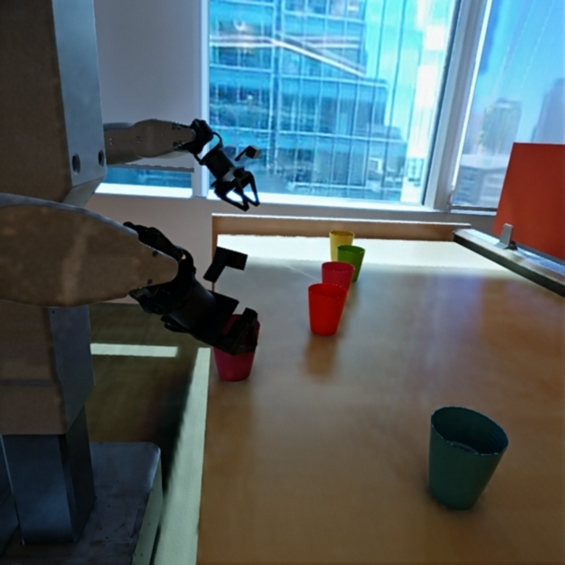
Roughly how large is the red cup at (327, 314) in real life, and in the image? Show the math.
Actual span ≈ 10.7 cm
Opposite edges: (327, 283), (327, 336)
Apparent span = 336 - 283 = 53 px
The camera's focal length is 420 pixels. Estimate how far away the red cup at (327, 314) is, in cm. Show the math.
Distance = focal length * actual span / apparent span = 420 * 10.7 / 53 = 84.8 cm
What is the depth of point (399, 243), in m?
1.571
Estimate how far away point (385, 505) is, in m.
0.448
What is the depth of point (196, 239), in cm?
255.5
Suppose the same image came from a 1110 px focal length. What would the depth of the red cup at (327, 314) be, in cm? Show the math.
Distance = focal length * actual span / apparent span = 1110 * 10.7 / 53 = 224.1 cm
